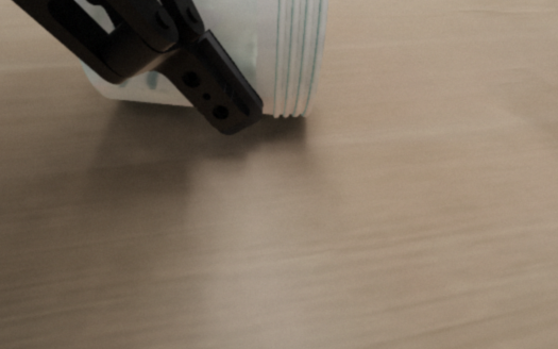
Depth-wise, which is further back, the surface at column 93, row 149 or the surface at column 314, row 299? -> the surface at column 93, row 149
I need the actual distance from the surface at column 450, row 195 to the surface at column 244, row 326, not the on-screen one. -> 3.9 in
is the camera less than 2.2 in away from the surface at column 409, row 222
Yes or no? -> no
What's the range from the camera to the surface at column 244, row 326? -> 3.6 in
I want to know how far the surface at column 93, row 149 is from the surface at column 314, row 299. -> 4.5 in
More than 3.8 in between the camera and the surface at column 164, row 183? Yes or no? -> yes
